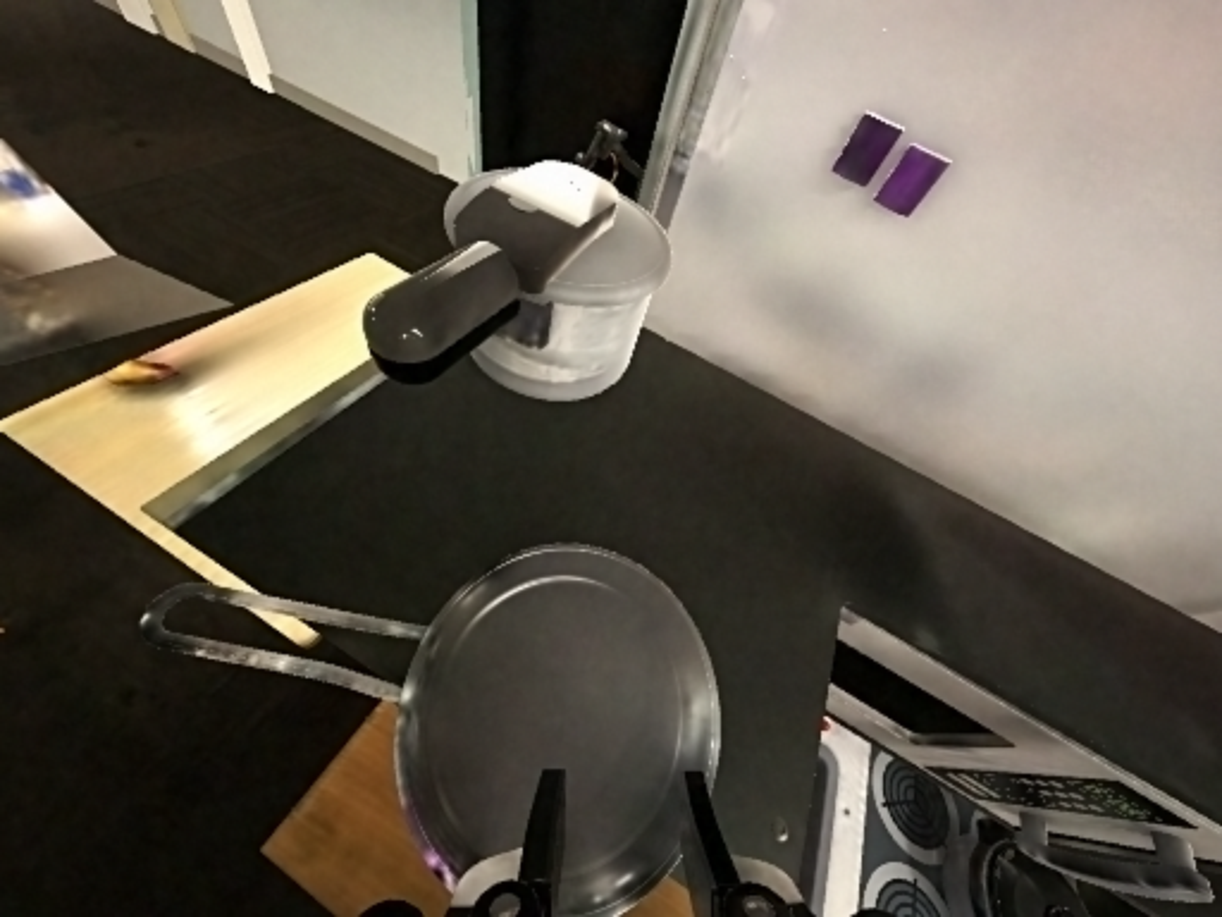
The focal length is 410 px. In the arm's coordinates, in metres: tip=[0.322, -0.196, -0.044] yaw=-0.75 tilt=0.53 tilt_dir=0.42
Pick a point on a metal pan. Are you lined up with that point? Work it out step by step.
Metal pan: at (507, 684)
Spot straight below the gripper: (589, 786)
Error right in the picture ≈ -0.036 m
Error up in the picture ≈ 0.035 m
Picture right, in the arm's axes = (cos(yaw), sin(yaw)) = (cos(-0.75), sin(-0.75)) = (0.732, -0.682)
Picture up, in the arm's axes = (-sin(yaw), cos(yaw)) = (0.682, 0.732)
Move = error right * picture right + error up * picture up = -0.036 * (0.732, -0.682) + 0.035 * (0.682, 0.732) = (-0.002, 0.050) m
New position = tip + move = (0.322, -0.196) + (-0.002, 0.050) = (0.320, -0.146) m
Distance to move = sqrt((-0.002)^2 + 0.050^2) = 0.050 m
Lined up (within 0.02 m)? 0.050 >= 0.02, so no
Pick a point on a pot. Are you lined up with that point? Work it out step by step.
Pot: at (562, 342)
Spot straight below the gripper: (589, 786)
Error right in the picture ≈ -0.030 m
Error up in the picture ≈ 0.194 m
Picture right, in the arm's axes = (cos(yaw), sin(yaw)) = (cos(-0.75), sin(-0.75)) = (0.732, -0.682)
Picture up, in the arm's axes = (-sin(yaw), cos(yaw)) = (0.682, 0.732)
Move = error right * picture right + error up * picture up = -0.030 * (0.732, -0.682) + 0.194 * (0.682, 0.732) = (0.110, 0.162) m
New position = tip + move = (0.322, -0.196) + (0.110, 0.162) = (0.432, -0.034) m
Distance to move = sqrt(0.110^2 + 0.162^2) = 0.196 m
Lined up (within 0.02 m)? 0.196 >= 0.02, so no
